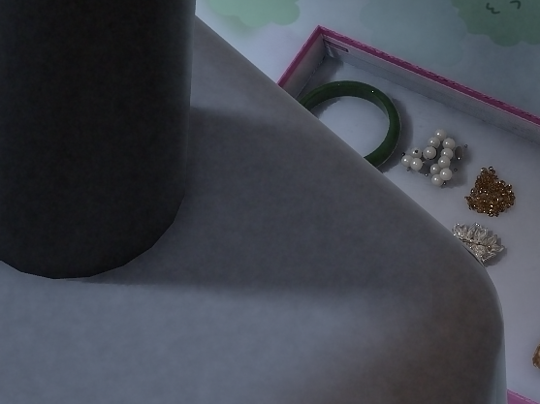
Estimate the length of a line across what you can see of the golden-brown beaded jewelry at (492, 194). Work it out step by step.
Actual span ~ 2.8 cm
Endpoints: (475, 184), (510, 205)
Apparent span = sqrt((510 - 475)**2 + (205 - 184)**2) = 41 px
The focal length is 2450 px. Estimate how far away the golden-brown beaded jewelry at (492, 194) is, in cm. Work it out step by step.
Depth = focal length * actual span / apparent span = 2450 * 2.8 / 41 = 167.3 cm
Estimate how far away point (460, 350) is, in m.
0.826
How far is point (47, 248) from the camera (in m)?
0.810
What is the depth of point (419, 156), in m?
1.641
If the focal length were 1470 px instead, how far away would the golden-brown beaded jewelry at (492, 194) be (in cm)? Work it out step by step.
Depth = focal length * actual span / apparent span = 1470 * 2.8 / 41 = 100.4 cm
